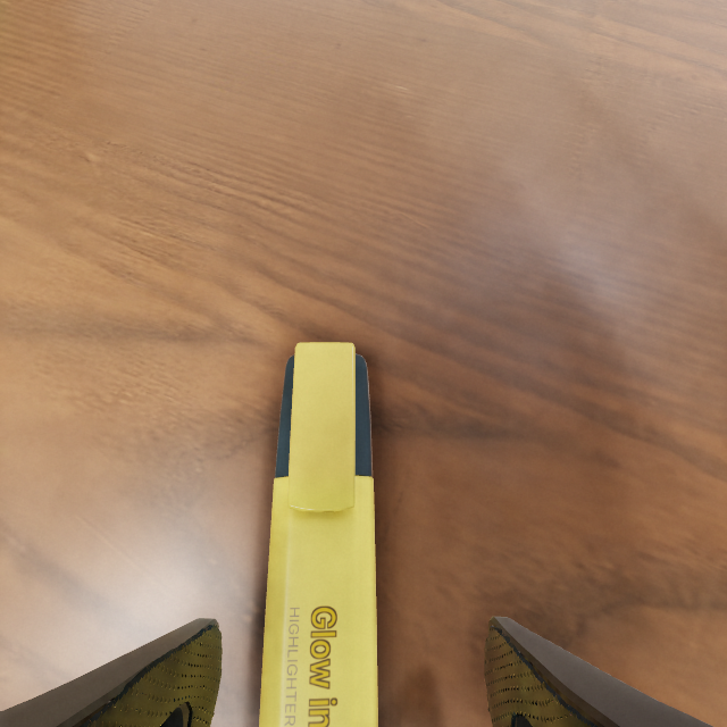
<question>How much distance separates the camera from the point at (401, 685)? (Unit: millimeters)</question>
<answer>The point at (401, 685) is at a depth of 87 millimetres.</answer>
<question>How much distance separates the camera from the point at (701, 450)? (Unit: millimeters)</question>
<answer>The point at (701, 450) is at a depth of 110 millimetres.</answer>
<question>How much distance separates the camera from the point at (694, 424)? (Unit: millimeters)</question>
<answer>The point at (694, 424) is at a depth of 113 millimetres.</answer>
